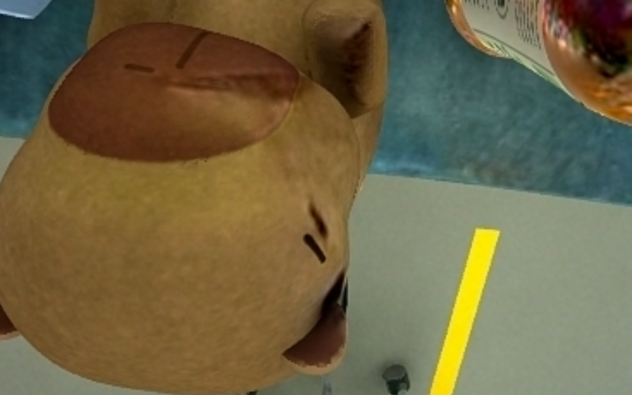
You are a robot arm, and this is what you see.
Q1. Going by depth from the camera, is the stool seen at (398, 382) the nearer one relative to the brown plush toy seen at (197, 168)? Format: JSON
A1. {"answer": false}

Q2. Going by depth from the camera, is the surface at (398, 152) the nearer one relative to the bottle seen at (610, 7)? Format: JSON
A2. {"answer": false}

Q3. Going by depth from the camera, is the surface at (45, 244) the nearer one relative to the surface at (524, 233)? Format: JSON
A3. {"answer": true}

